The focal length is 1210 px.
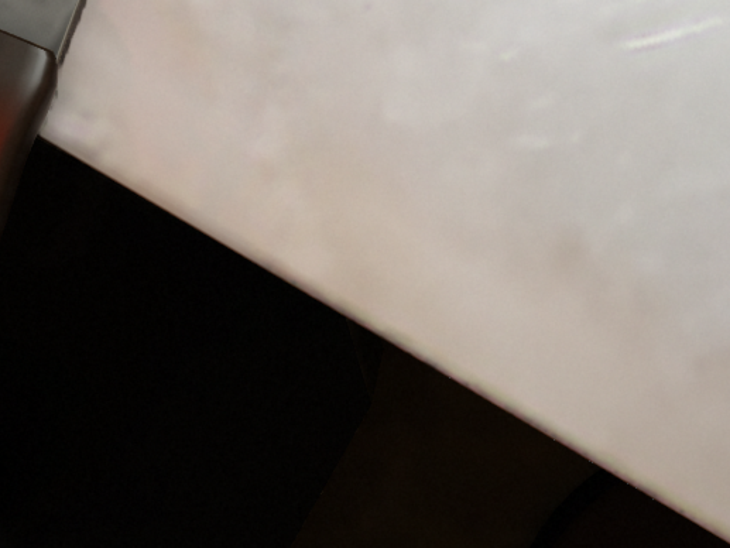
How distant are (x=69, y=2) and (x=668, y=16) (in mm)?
141

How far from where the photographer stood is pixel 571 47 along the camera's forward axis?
0.285 m

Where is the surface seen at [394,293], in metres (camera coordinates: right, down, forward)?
(0.007, 0.005, 0.296)

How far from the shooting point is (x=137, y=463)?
3.365ft

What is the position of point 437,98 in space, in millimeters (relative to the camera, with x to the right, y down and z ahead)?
(17, -42, 289)

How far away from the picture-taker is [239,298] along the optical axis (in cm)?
99.7

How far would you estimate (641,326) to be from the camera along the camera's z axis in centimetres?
29.5

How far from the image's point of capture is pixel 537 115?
28.8cm

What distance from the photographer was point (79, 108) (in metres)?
0.293

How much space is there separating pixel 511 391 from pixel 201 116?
0.332 ft

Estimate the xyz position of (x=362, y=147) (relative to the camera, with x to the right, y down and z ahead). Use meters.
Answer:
(-0.001, -0.031, 0.292)

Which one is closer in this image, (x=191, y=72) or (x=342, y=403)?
(x=191, y=72)

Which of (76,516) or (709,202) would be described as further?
(76,516)

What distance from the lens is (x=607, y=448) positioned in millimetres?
299

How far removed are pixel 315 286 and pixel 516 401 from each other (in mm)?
57

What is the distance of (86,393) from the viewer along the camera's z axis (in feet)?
3.341

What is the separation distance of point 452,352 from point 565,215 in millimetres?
44

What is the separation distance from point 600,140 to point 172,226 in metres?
0.734

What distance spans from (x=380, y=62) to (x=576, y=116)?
1.93 inches

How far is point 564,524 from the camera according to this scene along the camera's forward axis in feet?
4.052
